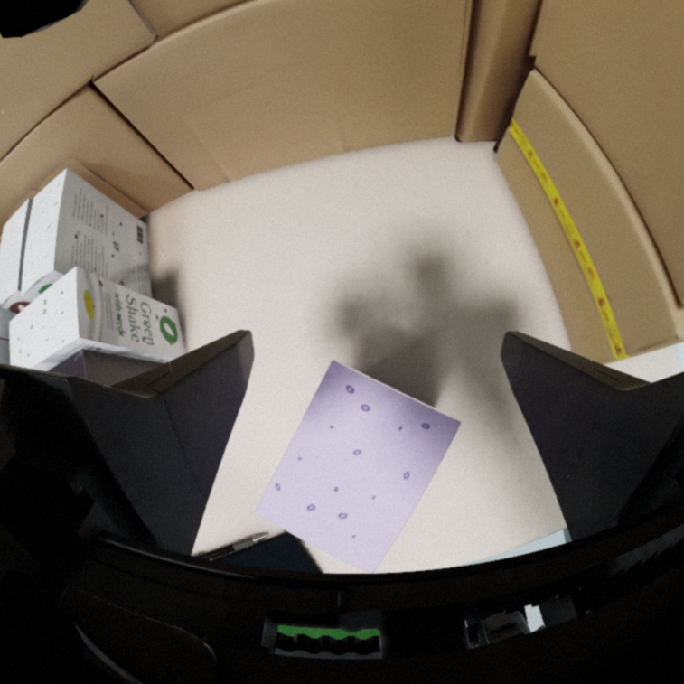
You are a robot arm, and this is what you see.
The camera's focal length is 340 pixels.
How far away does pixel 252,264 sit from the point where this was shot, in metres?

approx. 0.379 metres

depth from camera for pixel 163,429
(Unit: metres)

approx. 0.062 metres

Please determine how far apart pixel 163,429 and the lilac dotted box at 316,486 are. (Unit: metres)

approx. 0.148 metres

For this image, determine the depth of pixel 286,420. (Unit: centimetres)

approx. 34.7 centimetres

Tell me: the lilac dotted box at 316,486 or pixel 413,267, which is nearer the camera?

the lilac dotted box at 316,486

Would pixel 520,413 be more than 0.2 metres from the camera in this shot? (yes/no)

yes

